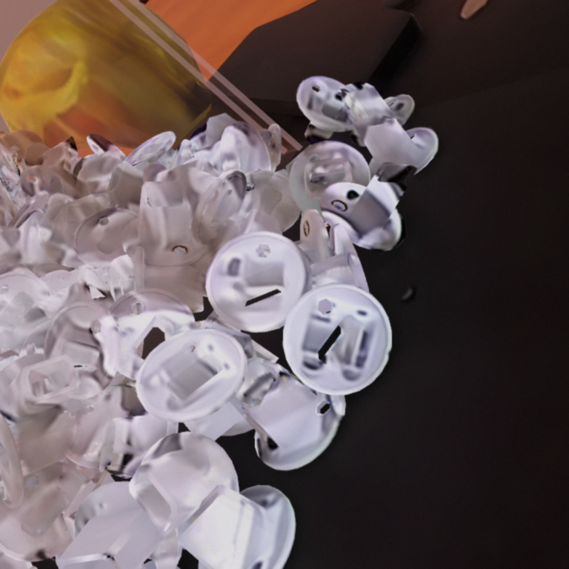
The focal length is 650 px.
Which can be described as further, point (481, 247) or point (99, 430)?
point (99, 430)

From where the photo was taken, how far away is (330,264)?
206mm

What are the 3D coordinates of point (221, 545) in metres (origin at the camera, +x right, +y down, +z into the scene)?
(-0.017, 0.069, 0.172)

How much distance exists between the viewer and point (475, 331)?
18.7cm

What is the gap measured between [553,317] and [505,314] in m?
0.01

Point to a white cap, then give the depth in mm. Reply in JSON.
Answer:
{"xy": [176, 498], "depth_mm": 171}

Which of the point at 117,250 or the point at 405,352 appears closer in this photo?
the point at 405,352

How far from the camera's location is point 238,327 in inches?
7.86

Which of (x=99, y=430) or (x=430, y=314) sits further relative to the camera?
(x=99, y=430)

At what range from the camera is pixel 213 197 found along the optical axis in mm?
252

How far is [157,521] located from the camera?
176 mm

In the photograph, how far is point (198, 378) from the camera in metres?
0.20

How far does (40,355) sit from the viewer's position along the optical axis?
0.774 ft

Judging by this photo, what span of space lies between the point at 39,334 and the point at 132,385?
0.05 metres

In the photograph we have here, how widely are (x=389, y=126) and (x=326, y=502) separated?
0.484 feet

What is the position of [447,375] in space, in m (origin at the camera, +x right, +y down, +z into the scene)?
(0.046, 0.025, 0.183)

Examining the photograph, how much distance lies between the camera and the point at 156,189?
9.99 inches
